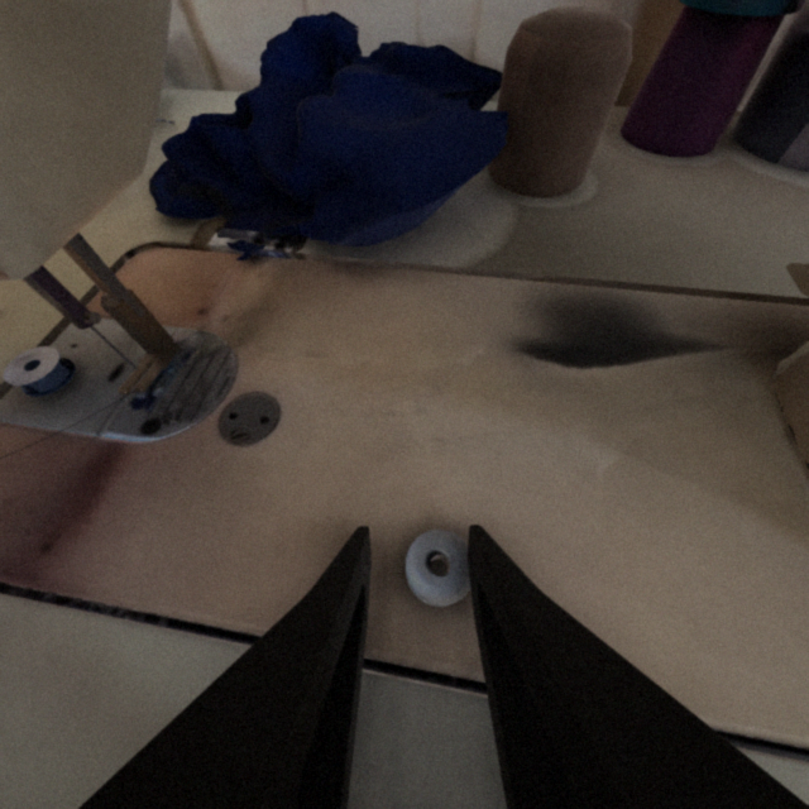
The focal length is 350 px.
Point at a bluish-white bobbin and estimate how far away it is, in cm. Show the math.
Pixel: (430, 584)
Edges: (406, 568), (468, 568)
Size in pixels = 468 − 406 = 62 px
Real size ≈ 1.9 cm
Distance from the camera = focal length × real size / size in pixels = 350 × 1.9 / 62 = 10.7 cm
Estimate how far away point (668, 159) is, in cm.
25.2
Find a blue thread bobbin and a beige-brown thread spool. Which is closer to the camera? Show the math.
Blue thread bobbin: pixel (49, 367), depth ≈ 14.8 cm
Beige-brown thread spool: pixel (569, 118), depth ≈ 18.9 cm
Depths: 14.8 < 18.9
Closer to the camera: blue thread bobbin
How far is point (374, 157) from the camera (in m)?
0.17
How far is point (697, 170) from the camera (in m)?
0.24
